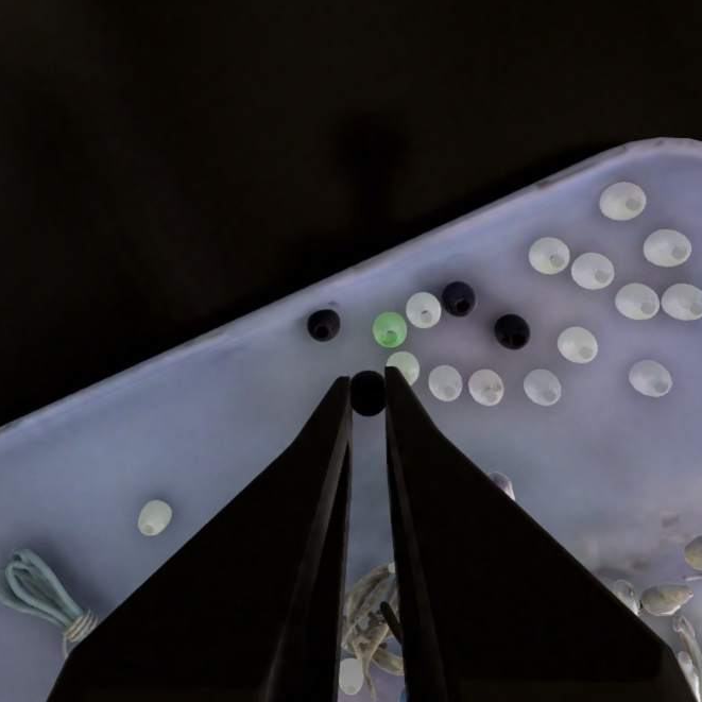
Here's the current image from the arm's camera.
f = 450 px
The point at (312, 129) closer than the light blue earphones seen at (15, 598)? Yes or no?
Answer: Yes
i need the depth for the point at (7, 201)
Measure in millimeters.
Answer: 135 millimeters
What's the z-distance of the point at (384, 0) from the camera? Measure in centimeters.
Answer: 10.8 centimeters
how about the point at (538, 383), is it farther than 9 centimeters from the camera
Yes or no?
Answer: Yes
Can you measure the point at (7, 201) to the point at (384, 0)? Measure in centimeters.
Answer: 12.7 centimeters
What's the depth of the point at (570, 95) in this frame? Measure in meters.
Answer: 0.115 meters
